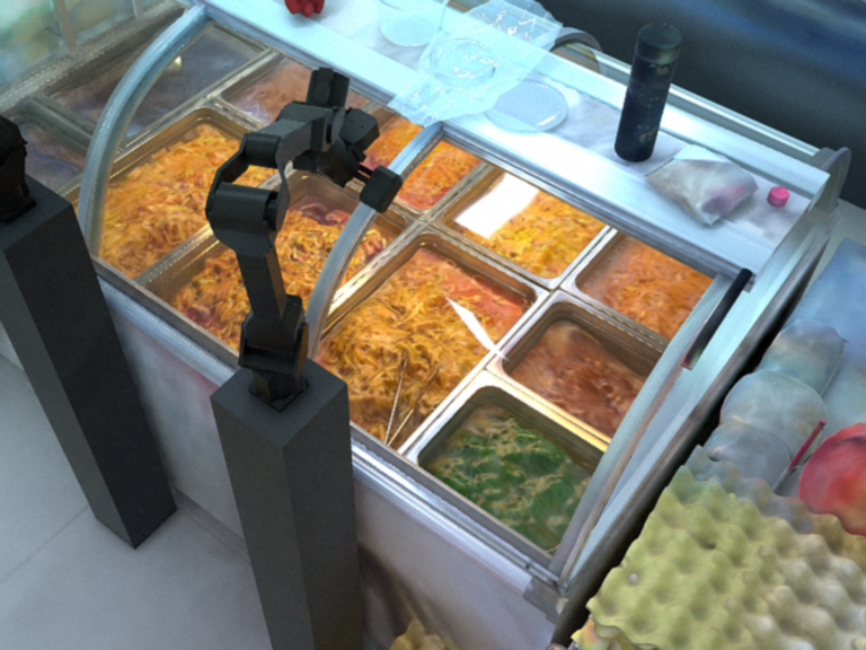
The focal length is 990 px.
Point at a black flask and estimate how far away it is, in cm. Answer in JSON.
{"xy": [648, 79], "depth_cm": 147.9}
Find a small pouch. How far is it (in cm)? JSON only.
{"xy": [713, 179], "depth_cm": 153.3}
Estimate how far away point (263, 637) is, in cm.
227.2
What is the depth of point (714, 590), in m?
1.38
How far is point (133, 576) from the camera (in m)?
2.36
